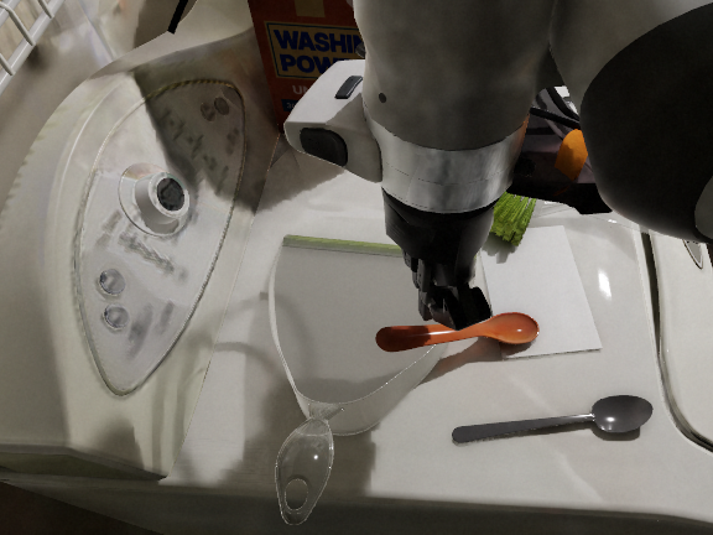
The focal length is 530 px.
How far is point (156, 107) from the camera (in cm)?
49.4
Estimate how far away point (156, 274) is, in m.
0.462
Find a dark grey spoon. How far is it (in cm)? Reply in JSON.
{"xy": [625, 415], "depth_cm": 47.5}
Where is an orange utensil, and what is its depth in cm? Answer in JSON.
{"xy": [505, 332], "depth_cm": 51.2}
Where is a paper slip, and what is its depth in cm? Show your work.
Pixel: (542, 296)
Edges: (490, 301), (581, 282)
Size in pixels = √((581 − 490)² + (301 − 282)²) = 93 px
True size ≈ 9.9 cm
Distance = focal length × true size / size in pixels = 530 × 9.9 / 93 = 56.4 cm
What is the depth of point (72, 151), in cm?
41.4
